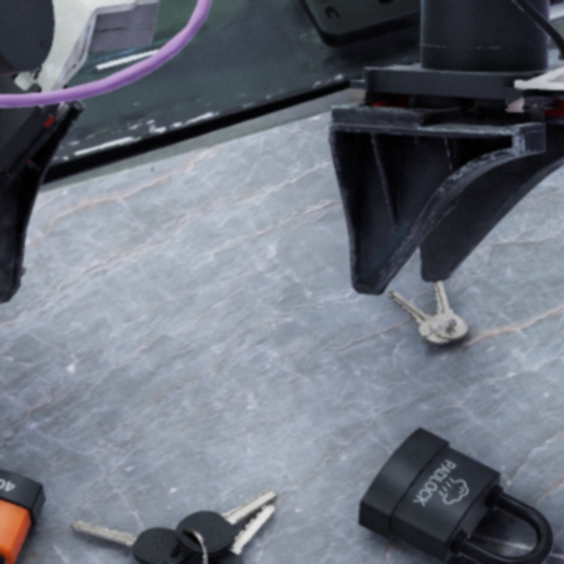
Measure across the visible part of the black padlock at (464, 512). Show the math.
True span: about 9.0 cm
Opposite edges: (380, 471), (549, 555)
Span in pixels = sqrt((549 - 380)^2 + (555 - 471)^2) = 189 px
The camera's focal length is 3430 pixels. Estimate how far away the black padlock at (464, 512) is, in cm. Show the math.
Distance from the camera = focal length * true span / span in pixels = 3430 * 9.0 / 189 = 163.3 cm
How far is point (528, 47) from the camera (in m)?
1.509
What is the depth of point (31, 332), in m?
1.766
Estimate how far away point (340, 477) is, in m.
1.688
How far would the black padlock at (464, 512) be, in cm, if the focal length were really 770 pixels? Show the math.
Distance from the camera = focal length * true span / span in pixels = 770 * 9.0 / 189 = 36.7 cm
